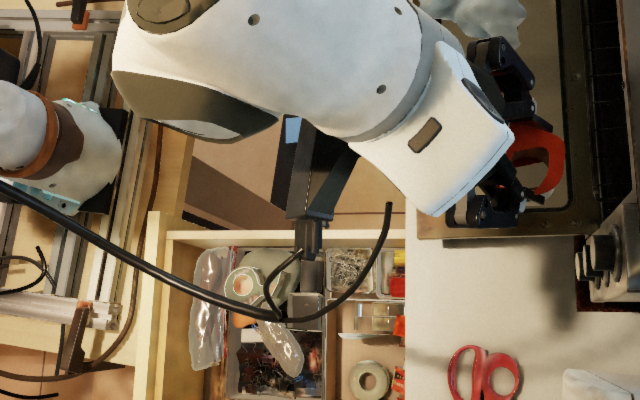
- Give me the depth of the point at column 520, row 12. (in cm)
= 73.1
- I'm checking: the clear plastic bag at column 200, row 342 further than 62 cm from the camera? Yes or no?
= yes
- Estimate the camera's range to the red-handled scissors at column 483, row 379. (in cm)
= 74.4
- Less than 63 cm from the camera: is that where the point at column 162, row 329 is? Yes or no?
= no
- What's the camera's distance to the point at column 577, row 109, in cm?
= 71.5
